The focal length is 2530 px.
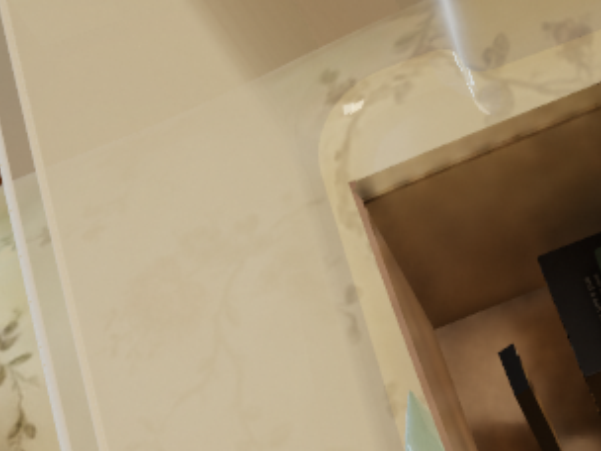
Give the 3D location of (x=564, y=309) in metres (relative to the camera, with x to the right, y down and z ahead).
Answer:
(0.079, 0.025, 0.755)

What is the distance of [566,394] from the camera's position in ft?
2.597

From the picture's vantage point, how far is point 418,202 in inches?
29.19

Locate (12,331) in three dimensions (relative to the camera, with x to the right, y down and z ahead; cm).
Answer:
(-9.8, 3.6, 86.1)

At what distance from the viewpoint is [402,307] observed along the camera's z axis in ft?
2.359

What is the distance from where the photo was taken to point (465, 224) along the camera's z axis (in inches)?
29.98

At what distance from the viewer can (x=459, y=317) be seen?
2.667 feet

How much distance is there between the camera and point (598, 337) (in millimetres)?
747

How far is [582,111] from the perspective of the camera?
28.46 inches

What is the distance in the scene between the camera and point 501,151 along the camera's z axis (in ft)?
2.393

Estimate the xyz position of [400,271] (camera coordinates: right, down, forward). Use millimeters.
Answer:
(30, 14, 769)

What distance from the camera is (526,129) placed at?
725mm
